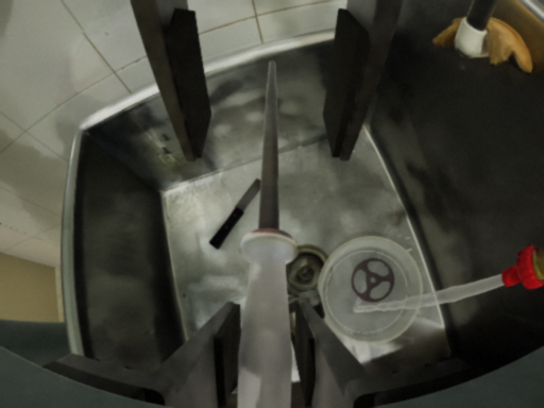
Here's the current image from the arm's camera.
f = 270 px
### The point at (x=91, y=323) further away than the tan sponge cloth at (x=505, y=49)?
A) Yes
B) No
A)

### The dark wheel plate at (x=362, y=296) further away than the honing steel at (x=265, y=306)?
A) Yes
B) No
A)

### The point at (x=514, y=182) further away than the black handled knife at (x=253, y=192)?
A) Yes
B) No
B)

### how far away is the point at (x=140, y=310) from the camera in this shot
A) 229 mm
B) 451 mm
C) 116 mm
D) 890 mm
B)

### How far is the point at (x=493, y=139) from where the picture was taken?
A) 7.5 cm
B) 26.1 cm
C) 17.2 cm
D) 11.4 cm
B)

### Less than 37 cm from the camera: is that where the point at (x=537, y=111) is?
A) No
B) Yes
B)

